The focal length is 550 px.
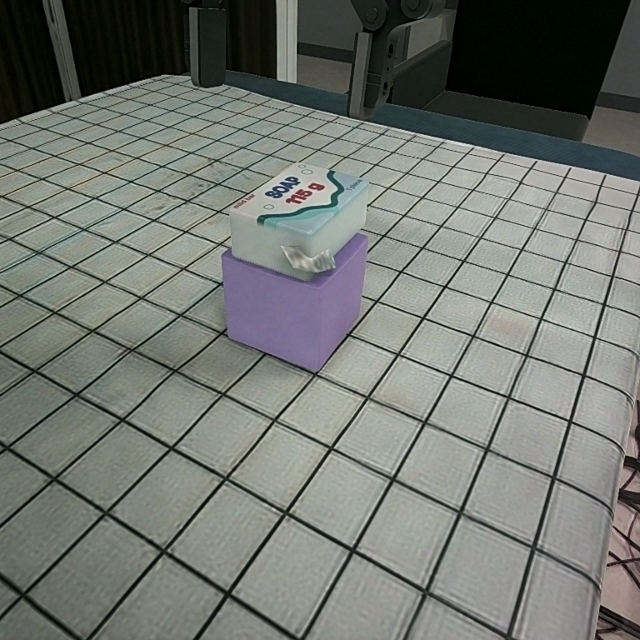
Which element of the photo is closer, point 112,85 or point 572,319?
point 572,319

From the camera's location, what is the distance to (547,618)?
23.9 centimetres

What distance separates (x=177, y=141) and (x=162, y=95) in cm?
17.9

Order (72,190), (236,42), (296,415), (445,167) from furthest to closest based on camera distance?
(236,42)
(445,167)
(72,190)
(296,415)

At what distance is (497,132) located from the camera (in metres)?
0.717

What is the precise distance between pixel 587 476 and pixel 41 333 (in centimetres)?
35.0

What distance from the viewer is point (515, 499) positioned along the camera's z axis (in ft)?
0.937

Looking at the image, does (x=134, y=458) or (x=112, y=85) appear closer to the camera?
(x=134, y=458)

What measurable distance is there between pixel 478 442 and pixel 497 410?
3.0 cm

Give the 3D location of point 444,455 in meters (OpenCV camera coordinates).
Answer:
(0.069, 0.075, 0.306)

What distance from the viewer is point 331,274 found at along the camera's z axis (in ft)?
1.054

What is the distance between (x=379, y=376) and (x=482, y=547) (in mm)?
121

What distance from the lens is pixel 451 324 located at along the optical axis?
398mm

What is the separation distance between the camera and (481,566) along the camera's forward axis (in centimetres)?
25.7

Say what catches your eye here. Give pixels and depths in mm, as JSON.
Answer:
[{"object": "purple cube", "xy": [254, 304], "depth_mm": 344}]

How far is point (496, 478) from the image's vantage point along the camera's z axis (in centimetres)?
29.5

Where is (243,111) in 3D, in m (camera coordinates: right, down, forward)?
(-0.103, -0.281, 0.742)

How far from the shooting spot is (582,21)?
150.8 centimetres
